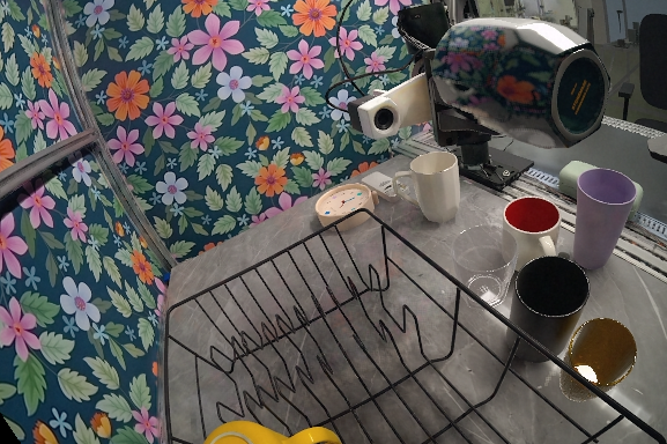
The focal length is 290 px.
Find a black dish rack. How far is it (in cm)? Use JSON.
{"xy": [582, 382], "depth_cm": 13.7}
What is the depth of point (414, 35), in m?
0.305
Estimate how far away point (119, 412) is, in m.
0.224
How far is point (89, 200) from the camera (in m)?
0.413
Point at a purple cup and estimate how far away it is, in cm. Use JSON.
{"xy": [607, 190], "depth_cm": 31.7}
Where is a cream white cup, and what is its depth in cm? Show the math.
Position in the image: (438, 195)
Edges: (393, 187), (460, 187)
Span in the image = 460 − 393 = 67 px
Actual span ≈ 11.8 cm
Depth = focal length × actual span / span in the image = 290 × 11.8 / 67 = 51.1 cm
